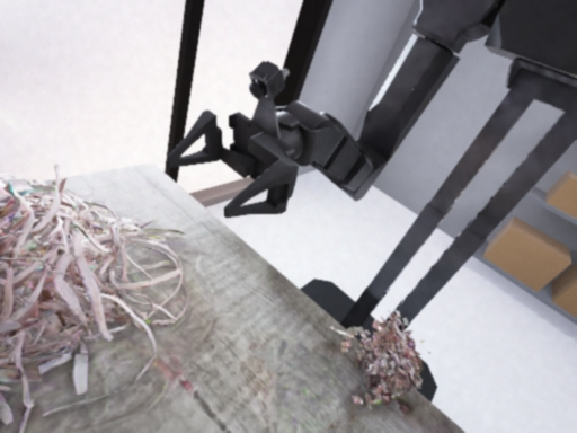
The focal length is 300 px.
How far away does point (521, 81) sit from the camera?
1.780ft

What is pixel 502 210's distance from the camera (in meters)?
0.61

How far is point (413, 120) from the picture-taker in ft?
1.96

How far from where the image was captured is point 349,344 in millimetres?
465

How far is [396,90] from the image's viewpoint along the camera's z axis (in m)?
0.57

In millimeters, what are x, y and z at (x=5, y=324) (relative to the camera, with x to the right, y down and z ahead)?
(-207, 79, 221)

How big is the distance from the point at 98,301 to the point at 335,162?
0.38 metres

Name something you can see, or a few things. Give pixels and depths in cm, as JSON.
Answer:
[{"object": "long flat strip", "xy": [54, 208], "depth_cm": 28.0}]

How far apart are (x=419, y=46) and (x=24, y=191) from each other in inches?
23.66

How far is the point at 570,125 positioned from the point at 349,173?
1.236 ft

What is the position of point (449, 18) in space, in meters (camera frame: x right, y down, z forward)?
(0.253, -0.312, 0.477)

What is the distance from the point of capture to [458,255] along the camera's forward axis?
68.2cm

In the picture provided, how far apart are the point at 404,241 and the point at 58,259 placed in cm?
68.8

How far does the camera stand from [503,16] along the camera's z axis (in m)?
0.44

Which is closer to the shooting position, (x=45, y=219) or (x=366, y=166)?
(x=45, y=219)

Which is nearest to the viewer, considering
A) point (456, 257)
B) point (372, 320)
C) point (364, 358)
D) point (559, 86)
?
point (364, 358)

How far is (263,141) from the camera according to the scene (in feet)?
1.12

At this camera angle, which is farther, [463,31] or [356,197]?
[356,197]
